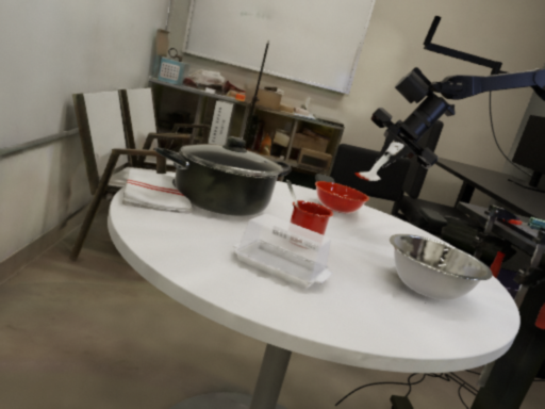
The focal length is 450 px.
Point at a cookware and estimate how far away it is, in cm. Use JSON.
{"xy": [235, 157], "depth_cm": 102.8}
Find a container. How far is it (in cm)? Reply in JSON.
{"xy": [288, 257], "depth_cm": 77.9}
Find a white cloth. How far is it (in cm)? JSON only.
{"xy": [155, 197], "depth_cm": 97.7}
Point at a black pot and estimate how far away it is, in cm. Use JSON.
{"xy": [195, 177], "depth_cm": 100.5}
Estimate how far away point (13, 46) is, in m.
1.538
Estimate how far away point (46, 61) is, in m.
1.774
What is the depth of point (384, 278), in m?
0.915
